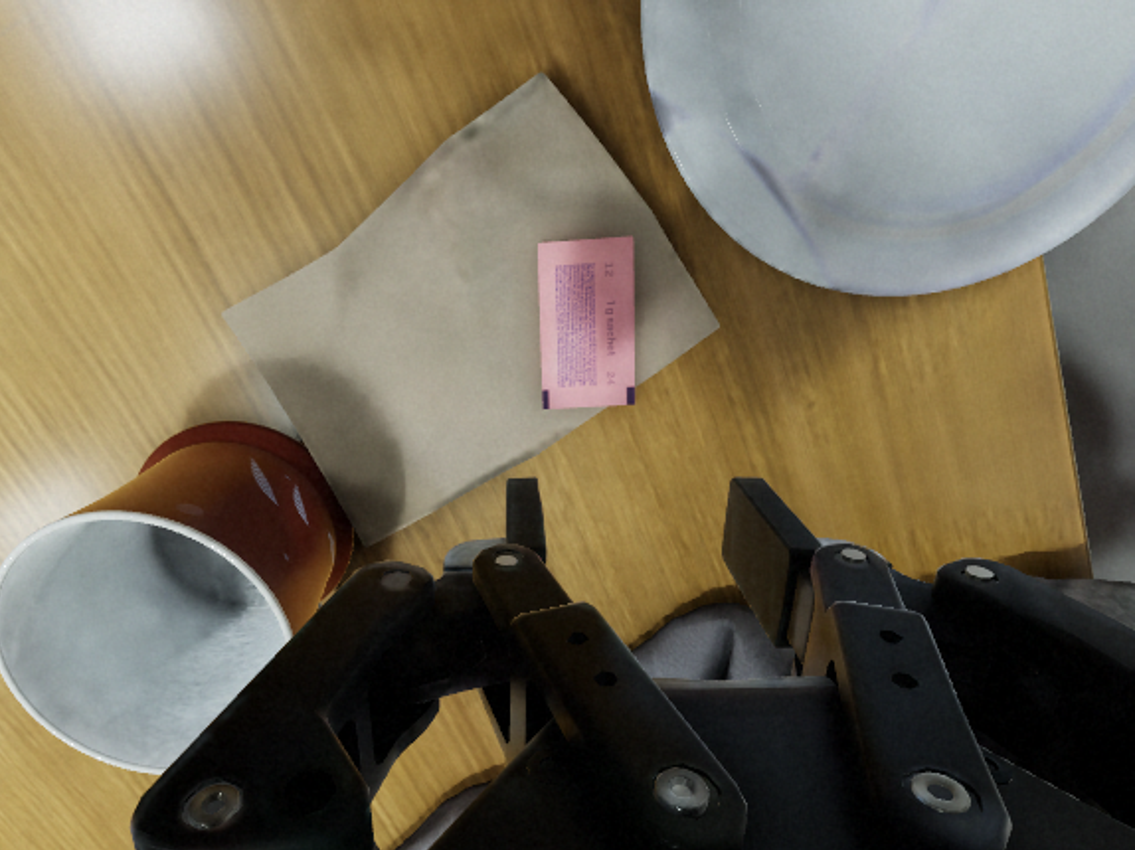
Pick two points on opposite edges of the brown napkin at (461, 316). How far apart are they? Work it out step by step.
Physical size ≈ 15.2 cm
Endpoints: (296, 431), (638, 194)
Size in the image = √((638 - 296)² + (431 - 194)²) = 416 px
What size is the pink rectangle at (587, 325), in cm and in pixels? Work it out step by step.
Physical size ≈ 6.0 cm
Endpoints: (585, 239), (590, 407)
Size in the image = √((590 - 585)² + (407 - 239)²) = 168 px
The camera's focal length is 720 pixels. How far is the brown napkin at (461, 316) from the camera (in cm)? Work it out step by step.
Depth = focal length · physical size / size in the image = 720 · 15.2 / 416 = 26.3 cm
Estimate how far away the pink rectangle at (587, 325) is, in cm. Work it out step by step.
Depth = focal length · physical size / size in the image = 720 · 6.0 / 168 = 25.7 cm
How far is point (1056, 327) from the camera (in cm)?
47.0
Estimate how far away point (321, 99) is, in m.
0.242
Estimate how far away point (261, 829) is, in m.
0.072
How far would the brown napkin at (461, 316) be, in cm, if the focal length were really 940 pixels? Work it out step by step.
Depth = focal length · physical size / size in the image = 940 · 15.2 / 416 = 34.3 cm
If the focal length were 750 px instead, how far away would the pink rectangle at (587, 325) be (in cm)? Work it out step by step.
Depth = focal length · physical size / size in the image = 750 · 6.0 / 168 = 26.8 cm
